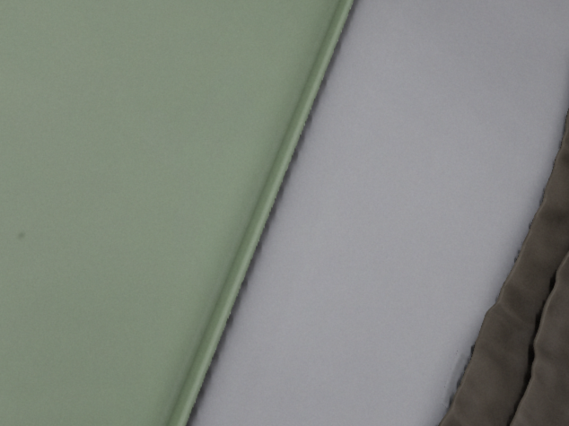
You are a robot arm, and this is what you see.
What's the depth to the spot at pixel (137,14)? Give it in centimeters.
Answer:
32.3 cm from the camera.
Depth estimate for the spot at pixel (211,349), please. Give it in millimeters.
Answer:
279 mm or so.
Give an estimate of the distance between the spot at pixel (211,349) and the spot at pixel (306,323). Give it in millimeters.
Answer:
Approximately 54 mm.
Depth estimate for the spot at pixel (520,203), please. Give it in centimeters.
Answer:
It's about 38.8 cm away.
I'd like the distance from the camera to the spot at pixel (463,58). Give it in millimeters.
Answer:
Depth: 402 mm.
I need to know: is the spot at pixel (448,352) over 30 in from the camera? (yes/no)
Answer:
no
